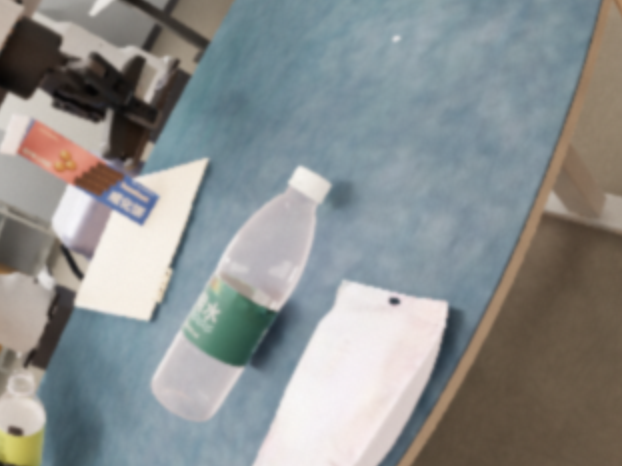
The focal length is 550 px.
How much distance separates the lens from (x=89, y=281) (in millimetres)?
822

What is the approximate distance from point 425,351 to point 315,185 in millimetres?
169

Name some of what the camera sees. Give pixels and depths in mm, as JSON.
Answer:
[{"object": "clear water bottle", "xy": [265, 285], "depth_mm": 412}, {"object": "manila folder", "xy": [121, 289], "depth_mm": 712}]

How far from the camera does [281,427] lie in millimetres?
352

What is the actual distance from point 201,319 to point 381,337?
15.4 cm

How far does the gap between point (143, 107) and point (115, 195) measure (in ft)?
0.73

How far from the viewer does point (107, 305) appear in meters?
0.73

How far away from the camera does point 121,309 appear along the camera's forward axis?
68.3cm

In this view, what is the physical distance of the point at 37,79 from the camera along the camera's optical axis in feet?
1.47

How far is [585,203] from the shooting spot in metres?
0.98

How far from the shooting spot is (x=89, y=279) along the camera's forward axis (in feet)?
2.71

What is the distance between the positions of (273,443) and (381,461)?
0.255 feet

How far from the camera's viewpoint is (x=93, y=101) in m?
0.49

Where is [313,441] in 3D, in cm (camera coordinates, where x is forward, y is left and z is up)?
(32.6, -0.4, -12.9)

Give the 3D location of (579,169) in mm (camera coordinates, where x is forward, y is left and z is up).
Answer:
(922, -491, 119)
